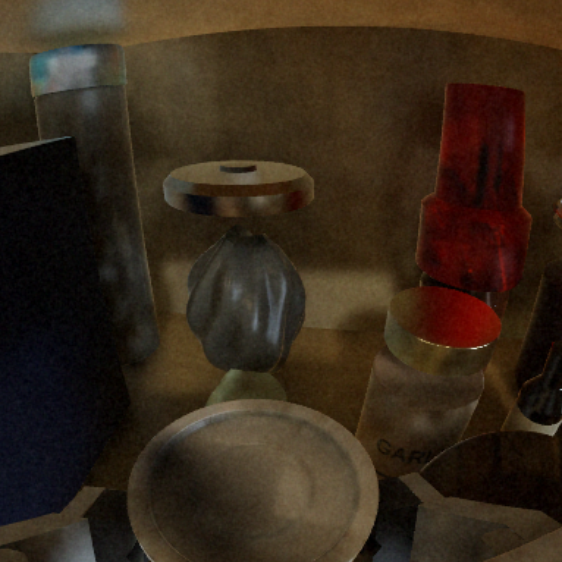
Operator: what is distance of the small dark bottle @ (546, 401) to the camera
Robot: 5.9in
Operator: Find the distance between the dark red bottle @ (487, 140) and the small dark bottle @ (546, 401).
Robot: 4.9in
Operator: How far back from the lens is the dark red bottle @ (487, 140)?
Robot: 6.3in
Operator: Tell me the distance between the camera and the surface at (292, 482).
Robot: 2.8in
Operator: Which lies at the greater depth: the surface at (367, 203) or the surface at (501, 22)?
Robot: the surface at (367, 203)
